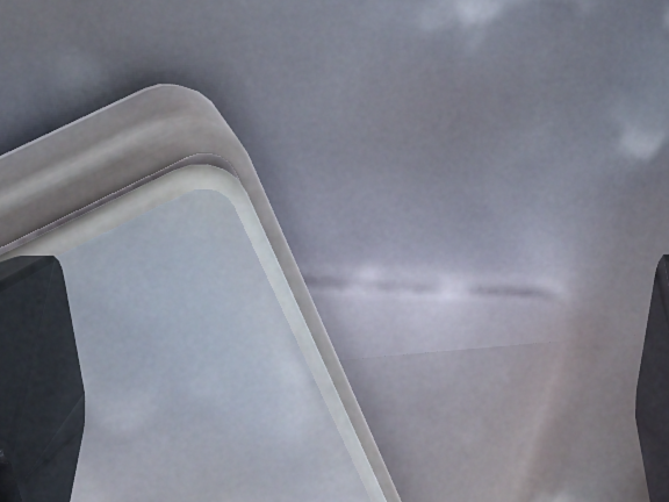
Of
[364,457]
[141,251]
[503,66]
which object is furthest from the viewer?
[503,66]

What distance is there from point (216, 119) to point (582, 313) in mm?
126

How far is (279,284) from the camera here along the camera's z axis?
178 mm

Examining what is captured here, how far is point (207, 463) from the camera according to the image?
0.188 meters

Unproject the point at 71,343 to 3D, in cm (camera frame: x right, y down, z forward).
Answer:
(-1.9, 0.7, 7.5)

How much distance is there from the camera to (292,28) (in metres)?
0.204

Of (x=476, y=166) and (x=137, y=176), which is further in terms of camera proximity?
(x=476, y=166)

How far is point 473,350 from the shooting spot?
10.08 inches

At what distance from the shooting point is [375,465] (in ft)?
0.692

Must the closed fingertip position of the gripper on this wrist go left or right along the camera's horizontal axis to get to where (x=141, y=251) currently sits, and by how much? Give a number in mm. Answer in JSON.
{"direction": "left", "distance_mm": 32}

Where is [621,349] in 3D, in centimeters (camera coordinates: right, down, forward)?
(7.6, 2.6, 27.4)

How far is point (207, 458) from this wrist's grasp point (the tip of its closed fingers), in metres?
0.119

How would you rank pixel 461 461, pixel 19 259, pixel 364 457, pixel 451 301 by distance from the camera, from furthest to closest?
1. pixel 461 461
2. pixel 451 301
3. pixel 364 457
4. pixel 19 259

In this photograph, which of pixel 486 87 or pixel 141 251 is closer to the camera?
pixel 141 251

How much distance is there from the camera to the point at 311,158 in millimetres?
218

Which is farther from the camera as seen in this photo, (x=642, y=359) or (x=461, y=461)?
(x=461, y=461)

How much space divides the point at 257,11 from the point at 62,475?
14.1 cm

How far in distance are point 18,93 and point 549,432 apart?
16.3 cm

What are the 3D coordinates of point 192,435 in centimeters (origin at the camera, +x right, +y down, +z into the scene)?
(-2.5, 3.2, 18.5)

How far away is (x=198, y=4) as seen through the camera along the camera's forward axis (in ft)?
0.641

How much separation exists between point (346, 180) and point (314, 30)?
34 mm

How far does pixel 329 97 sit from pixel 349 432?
0.068 metres

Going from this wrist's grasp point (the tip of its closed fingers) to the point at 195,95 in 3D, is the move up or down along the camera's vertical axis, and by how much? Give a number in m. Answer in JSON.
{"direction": "up", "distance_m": 0.033}

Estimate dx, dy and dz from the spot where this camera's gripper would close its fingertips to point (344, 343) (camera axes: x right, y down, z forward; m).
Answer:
(0.000, 0.015, 0.165)

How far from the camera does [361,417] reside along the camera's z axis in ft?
0.677

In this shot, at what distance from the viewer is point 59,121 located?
0.196 meters
